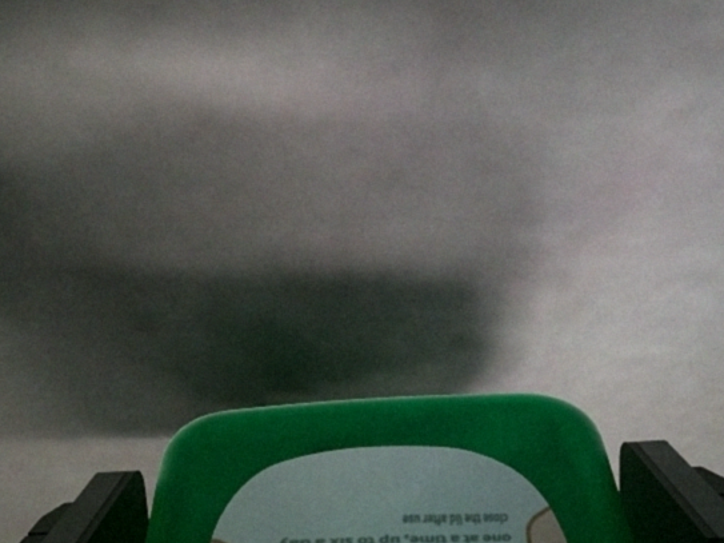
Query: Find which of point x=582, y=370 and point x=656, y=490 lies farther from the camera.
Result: point x=582, y=370
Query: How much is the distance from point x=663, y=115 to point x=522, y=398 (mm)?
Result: 50 mm
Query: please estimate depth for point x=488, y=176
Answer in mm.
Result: Somewhere near 135 mm.
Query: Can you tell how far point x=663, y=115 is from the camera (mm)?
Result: Close to 130 mm.
